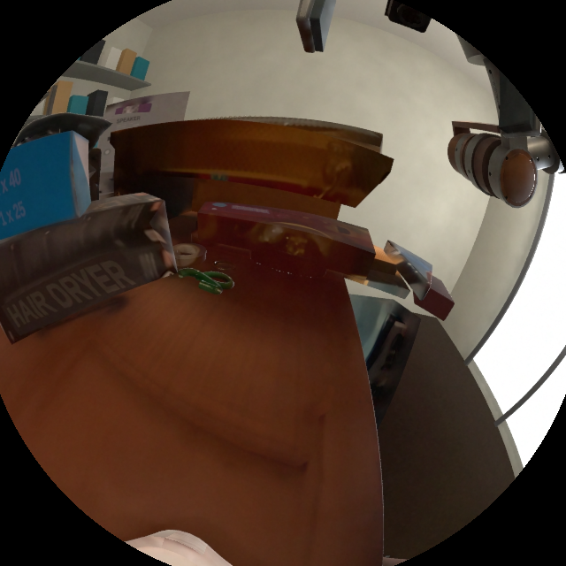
Is the tape roll at pixel (x=183, y=260) further away from the camera than the hair dryer box at pixel (x=49, y=270)? -> Yes.
Estimate the camera's range to the spot at (x=394, y=323). In cm, please. -> About 32.7 centimeters.
Estimate how far from the lens the spot at (x=128, y=217) is. In cm, please. -> About 13.8 centimeters.
Need the camera-distance difference: the spot at (x=374, y=402) minus the spot at (x=216, y=160). In cm, please. -> About 14.5 centimeters.
Is the spot at (x=132, y=230) nearer the camera than the spot at (x=259, y=156), or is it the reverse? -> The spot at (x=132, y=230).
Quick one: depth of the spot at (x=260, y=137) in cm? -> About 17.7 centimeters.
